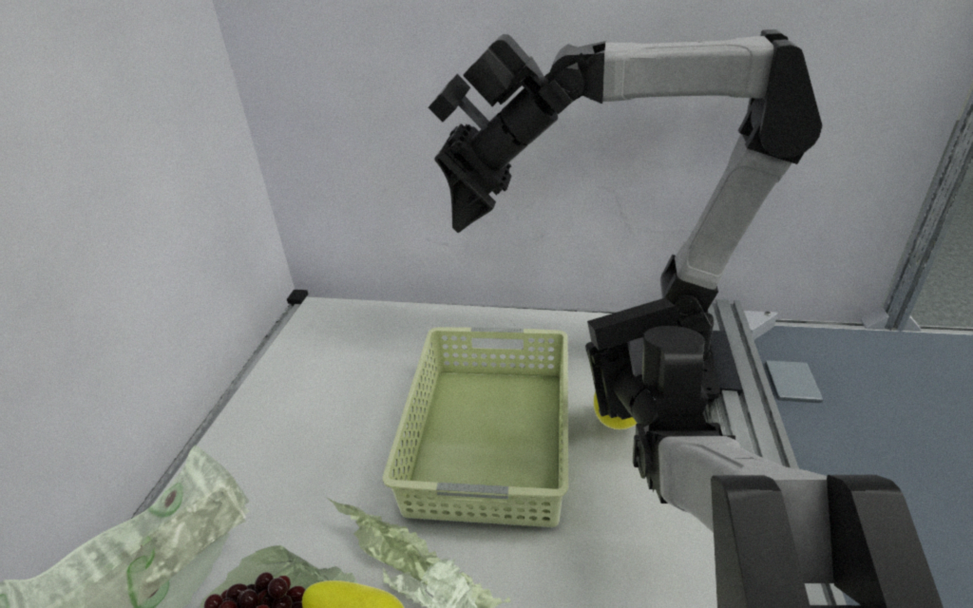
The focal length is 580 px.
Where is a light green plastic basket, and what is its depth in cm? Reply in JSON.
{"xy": [501, 435], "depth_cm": 80.7}
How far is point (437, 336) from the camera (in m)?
0.888
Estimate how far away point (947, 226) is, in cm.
87.1
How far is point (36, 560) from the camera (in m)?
0.626
